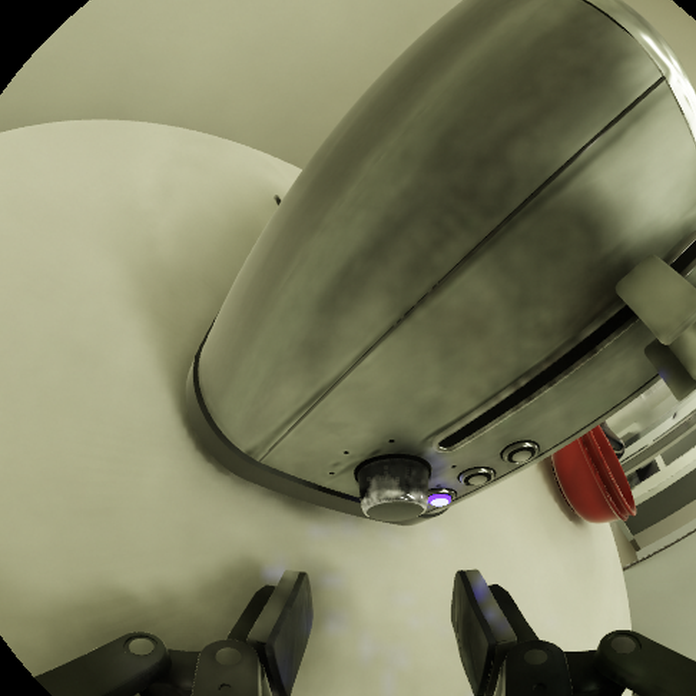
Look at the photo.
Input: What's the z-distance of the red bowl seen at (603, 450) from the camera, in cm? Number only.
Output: 34.4
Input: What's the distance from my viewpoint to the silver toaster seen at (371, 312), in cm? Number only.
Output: 6.4
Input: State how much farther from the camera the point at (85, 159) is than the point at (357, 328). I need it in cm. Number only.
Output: 9.8
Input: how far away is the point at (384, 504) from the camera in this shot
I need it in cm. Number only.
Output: 8.8
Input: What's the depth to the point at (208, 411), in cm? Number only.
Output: 10.4
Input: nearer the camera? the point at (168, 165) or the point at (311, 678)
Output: point at (311, 678)
